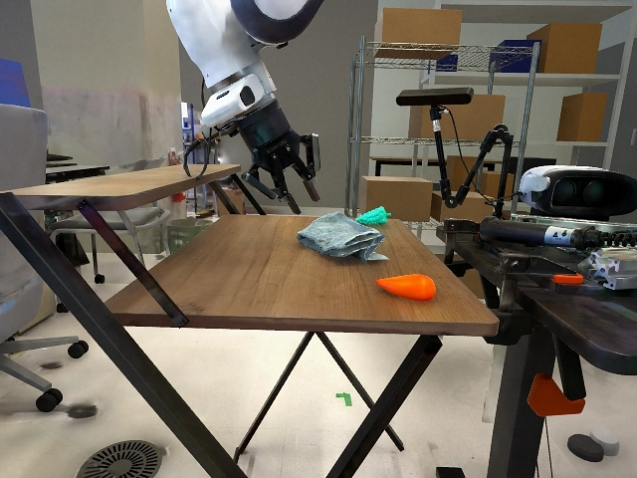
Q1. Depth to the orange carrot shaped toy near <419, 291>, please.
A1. 49.8 cm

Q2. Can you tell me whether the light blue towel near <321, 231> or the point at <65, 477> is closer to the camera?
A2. the light blue towel near <321, 231>

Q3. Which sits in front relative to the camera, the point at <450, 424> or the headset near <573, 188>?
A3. the headset near <573, 188>

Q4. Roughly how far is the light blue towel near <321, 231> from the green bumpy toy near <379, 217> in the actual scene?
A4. 25.2 cm

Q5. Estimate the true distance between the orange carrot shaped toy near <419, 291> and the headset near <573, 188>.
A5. 52.5 cm

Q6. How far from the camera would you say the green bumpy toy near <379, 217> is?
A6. 94.0 cm

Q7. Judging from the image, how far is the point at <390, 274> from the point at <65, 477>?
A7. 110.0 cm

